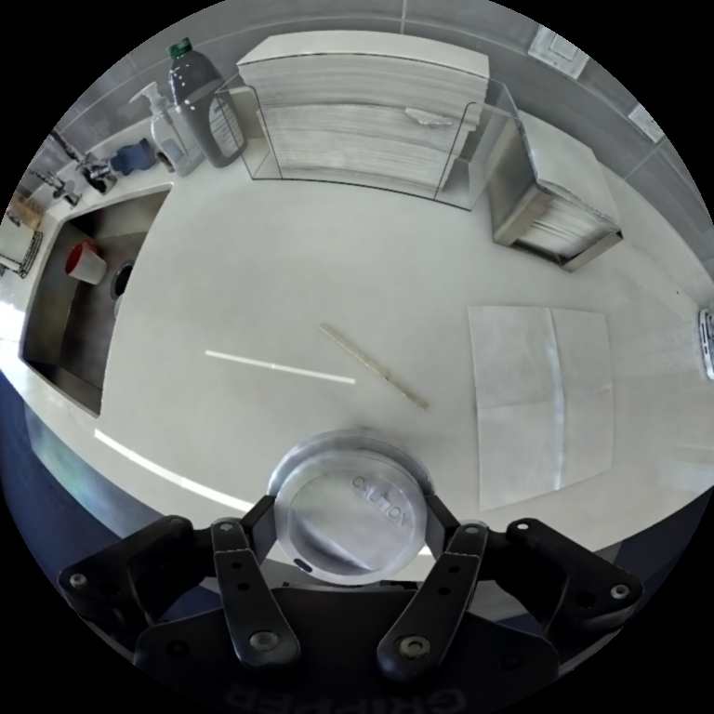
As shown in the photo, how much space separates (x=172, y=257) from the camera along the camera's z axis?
0.916 ft

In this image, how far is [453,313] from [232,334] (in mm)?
239

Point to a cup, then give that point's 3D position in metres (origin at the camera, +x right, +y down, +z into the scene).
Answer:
(83, 265), at (-0.704, -0.235, 0.377)

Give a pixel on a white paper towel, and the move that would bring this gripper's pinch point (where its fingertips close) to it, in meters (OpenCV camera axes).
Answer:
[522, 371], offset (0.189, -0.065, 0.132)

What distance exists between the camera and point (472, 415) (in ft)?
0.821

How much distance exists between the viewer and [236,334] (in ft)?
0.863

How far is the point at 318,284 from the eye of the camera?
0.885ft

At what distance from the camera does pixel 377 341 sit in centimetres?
26.1

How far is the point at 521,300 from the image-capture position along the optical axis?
10.53 inches

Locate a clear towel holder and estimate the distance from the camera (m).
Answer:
(488, 146), 0.178 m

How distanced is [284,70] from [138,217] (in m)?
0.528

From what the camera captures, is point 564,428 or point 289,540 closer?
point 289,540

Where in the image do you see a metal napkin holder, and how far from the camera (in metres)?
[515, 191], 0.213 metres

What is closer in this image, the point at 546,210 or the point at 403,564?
the point at 403,564

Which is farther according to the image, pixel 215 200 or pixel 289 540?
pixel 215 200

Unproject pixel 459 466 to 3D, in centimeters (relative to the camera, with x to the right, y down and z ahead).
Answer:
(10.7, 11.4, 24.3)

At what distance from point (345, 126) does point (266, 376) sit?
0.291m

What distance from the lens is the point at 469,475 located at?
0.791 feet

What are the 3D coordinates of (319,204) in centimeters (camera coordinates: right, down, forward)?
(-4.7, -18.8, 28.5)

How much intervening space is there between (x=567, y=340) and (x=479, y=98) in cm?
29.5

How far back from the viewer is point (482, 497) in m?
0.236
